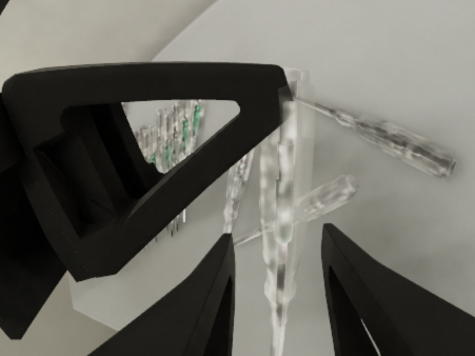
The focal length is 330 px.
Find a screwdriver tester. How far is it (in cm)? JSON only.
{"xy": [287, 236], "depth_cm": 10.5}
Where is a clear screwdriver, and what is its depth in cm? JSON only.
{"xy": [439, 157], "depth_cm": 16.2}
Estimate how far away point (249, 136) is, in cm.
9.2
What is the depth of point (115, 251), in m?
0.090
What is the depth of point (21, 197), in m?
0.095
